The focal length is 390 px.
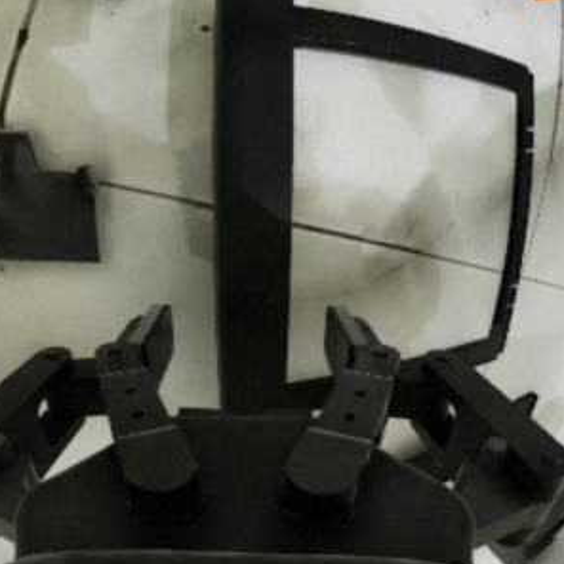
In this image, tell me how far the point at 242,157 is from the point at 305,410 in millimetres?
96

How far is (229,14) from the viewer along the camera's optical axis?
123mm

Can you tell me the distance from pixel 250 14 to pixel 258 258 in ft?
0.321

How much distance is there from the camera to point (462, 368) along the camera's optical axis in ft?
0.330

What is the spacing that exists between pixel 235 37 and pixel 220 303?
0.358 ft

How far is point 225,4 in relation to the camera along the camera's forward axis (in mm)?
122

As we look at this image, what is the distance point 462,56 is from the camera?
220 mm

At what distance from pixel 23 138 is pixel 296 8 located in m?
0.164

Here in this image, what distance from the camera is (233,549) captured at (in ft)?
0.165

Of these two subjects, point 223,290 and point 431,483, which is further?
point 223,290

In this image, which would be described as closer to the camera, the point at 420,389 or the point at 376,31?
the point at 420,389

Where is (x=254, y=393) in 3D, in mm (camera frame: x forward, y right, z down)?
(177, -12, 52)

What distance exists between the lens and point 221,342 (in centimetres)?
16.9

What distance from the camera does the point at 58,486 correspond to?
0.056m

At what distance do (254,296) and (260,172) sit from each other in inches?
1.99

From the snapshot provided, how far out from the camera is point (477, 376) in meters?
0.096

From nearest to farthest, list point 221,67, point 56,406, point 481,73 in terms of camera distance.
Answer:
point 56,406, point 221,67, point 481,73

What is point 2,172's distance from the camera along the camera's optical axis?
15.6cm

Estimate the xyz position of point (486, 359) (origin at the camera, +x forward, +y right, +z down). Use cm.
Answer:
(32.1, 18.8, 7.5)

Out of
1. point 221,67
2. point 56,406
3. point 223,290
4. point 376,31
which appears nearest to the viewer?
point 56,406

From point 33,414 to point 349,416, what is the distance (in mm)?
76

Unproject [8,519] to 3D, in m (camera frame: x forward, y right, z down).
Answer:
(0.051, -0.050, 0.047)

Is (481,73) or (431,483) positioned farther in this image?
(481,73)
